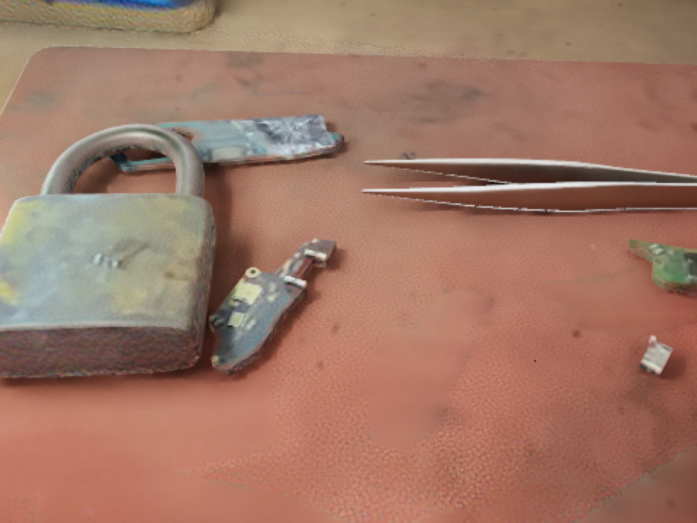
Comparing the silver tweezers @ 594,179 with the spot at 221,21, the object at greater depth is the spot at 221,21.
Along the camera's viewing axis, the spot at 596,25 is 27 centimeters out.
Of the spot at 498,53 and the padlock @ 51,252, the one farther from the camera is the spot at 498,53.
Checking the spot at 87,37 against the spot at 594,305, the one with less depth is the spot at 594,305.
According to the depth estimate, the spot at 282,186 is 21 centimeters from the camera.
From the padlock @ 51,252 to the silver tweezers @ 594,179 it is 13 centimeters.
